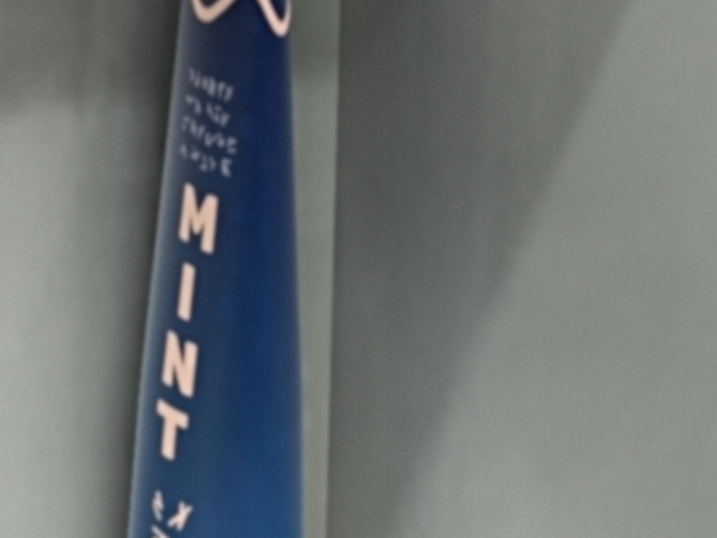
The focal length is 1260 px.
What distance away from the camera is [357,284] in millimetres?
251

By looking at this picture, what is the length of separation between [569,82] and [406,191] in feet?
0.152

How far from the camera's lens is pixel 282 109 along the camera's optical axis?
0.610ft

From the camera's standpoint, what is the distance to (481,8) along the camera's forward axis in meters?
0.208

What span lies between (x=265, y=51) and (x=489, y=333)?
0.071 m

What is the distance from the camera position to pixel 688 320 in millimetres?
188

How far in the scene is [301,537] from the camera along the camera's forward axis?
0.748 ft

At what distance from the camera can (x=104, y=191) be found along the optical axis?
0.714 feet

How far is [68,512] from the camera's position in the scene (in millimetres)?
233

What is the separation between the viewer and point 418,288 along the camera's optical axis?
0.236 m

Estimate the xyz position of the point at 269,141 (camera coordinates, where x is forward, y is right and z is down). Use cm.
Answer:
(18.5, -1.3, -1.9)

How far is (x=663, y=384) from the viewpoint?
0.194 metres

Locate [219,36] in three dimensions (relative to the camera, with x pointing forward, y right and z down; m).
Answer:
(0.183, -0.021, -0.034)

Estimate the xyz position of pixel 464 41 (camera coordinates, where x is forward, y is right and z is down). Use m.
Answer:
(0.213, 0.018, -0.039)
